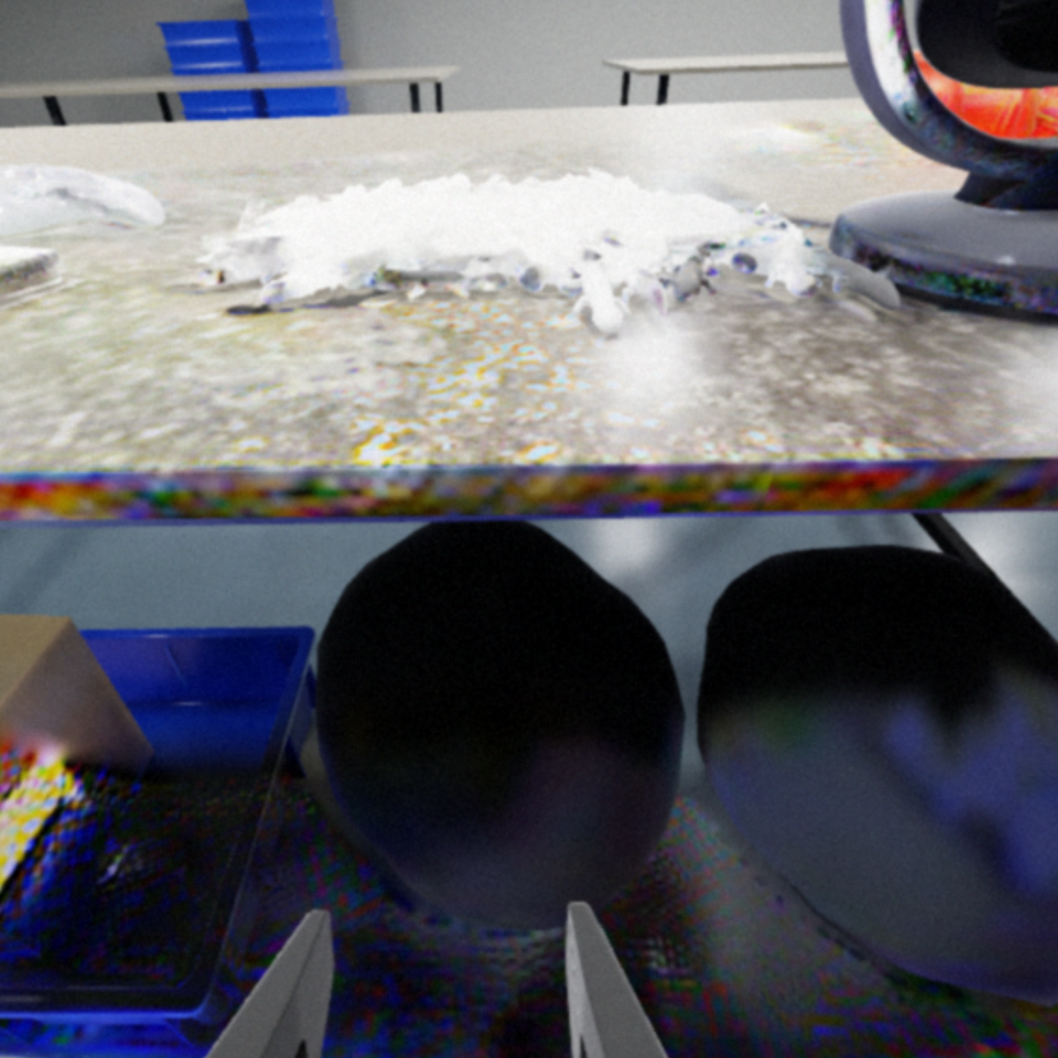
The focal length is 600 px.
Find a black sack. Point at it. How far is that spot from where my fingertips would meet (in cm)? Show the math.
Where the fingertips would meet: at (448, 933), depth ≈ 10.0 cm
Black sack: at (442, 709), depth ≈ 57.2 cm
Forward = object depth − fingertip depth = 57.2 − 10.0 = 47.2 cm
Right of the fingertips ≈ -3.8 cm
Down from the fingertips ≈ 16.6 cm
Straight-line distance = √(forward² + right² + down²) = √(47.2² + (-3.8)² + 16.6²) = 50.2 cm
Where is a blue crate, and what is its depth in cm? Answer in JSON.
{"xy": [218, 771], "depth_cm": 85.7}
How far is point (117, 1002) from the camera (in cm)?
54.1
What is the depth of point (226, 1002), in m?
0.631
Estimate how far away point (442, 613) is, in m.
0.610
